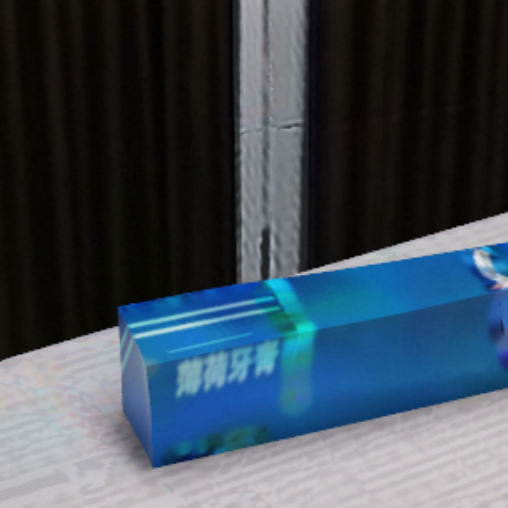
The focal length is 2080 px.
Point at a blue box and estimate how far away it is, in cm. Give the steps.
Location: (399, 313)
Edges: (347, 268), (377, 417)
Size in the image = √((377 − 347)² + (417 − 268)²) = 152 px
Real size ≈ 6.3 cm
Distance from the camera = focal length × real size / size in the image = 2080 × 6.3 / 152 = 86.2 cm
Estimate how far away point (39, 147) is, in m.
1.212
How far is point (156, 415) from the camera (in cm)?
81.2
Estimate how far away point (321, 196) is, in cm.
139.7
